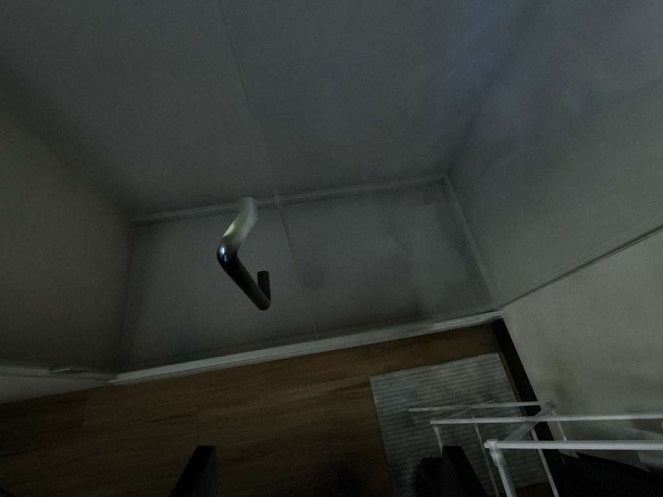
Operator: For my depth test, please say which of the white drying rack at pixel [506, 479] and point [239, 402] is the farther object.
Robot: Point [239, 402] is more distant.
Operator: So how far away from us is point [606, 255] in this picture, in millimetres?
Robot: Roughly 747 mm from the viewpoint.
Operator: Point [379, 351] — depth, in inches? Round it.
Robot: The camera is 51 in from point [379, 351].
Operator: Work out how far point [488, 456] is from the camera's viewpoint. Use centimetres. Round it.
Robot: Its depth is about 113 cm.
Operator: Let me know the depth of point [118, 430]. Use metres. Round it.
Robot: It's about 1.18 m away.
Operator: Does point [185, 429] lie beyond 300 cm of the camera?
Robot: nope
